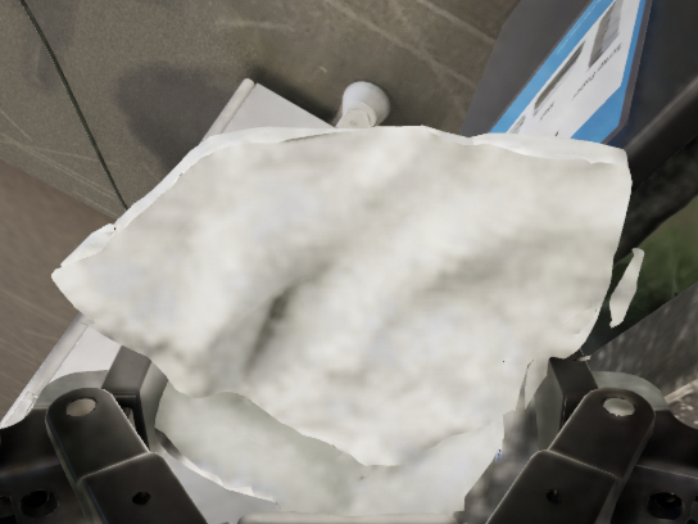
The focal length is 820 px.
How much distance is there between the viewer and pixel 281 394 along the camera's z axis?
0.471 ft

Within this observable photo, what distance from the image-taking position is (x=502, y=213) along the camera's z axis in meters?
0.132

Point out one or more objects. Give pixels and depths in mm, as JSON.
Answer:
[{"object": "white crumpled paper", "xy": [406, 373], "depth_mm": 141}]

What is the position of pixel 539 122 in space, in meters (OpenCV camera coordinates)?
(0.127, -0.093, 0.545)

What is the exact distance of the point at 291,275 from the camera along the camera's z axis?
0.460ft

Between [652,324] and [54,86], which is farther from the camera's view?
[54,86]

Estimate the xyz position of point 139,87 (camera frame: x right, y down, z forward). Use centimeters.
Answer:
(-37.2, -30.8, 145.3)

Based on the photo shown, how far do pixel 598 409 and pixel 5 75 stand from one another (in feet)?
5.299

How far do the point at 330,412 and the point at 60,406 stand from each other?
45mm

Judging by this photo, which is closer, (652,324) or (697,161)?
(652,324)

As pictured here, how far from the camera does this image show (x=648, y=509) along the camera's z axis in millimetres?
133

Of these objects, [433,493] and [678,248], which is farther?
[678,248]

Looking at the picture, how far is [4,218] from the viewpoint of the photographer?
1.946 meters

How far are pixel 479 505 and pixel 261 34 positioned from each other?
3.989ft

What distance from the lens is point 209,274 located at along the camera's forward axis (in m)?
0.127

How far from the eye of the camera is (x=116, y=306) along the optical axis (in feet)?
0.400

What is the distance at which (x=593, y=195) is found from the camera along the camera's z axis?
12.8cm

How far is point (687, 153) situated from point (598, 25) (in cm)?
16.4
